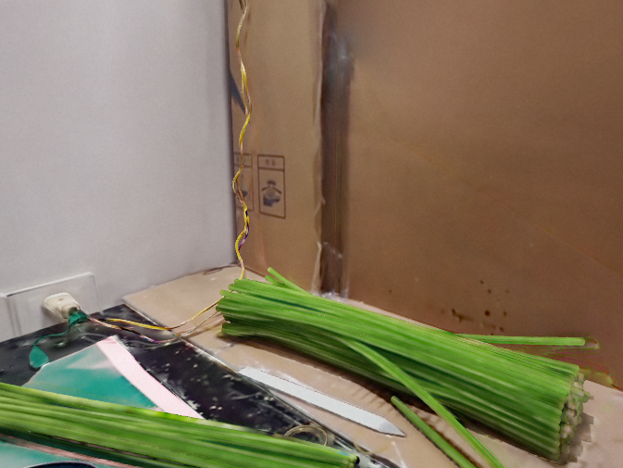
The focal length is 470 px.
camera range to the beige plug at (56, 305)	483 mm
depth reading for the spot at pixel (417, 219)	462 mm
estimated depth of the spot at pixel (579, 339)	357 mm
